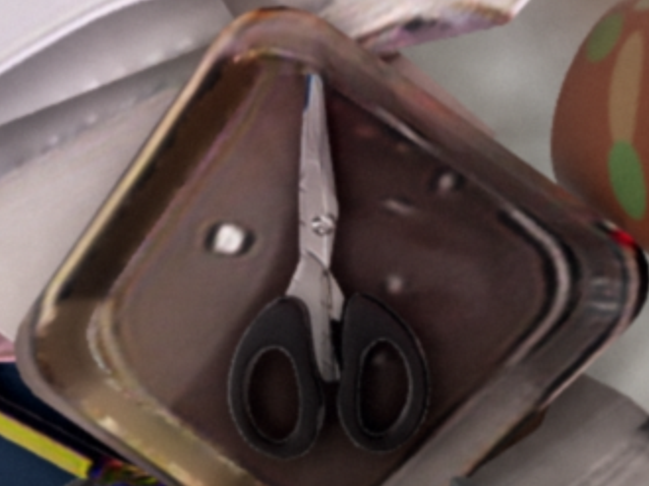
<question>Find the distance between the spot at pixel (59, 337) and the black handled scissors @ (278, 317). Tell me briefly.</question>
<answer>I'd say 7.0 cm.</answer>
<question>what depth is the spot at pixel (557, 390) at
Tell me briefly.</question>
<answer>Somewhere near 17.8 cm.</answer>
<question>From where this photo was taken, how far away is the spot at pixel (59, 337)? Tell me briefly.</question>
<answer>Estimated at 17.4 cm.</answer>
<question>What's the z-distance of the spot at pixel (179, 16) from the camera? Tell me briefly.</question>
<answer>Close to 16.7 cm.</answer>
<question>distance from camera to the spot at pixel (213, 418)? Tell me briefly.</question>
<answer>Roughly 18.4 cm.</answer>
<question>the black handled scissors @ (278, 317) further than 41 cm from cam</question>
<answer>no</answer>
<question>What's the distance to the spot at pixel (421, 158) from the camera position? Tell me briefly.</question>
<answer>Approximately 17.7 cm.</answer>
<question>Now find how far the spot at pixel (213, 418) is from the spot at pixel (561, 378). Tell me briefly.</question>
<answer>Around 11.7 cm, point to point.</answer>
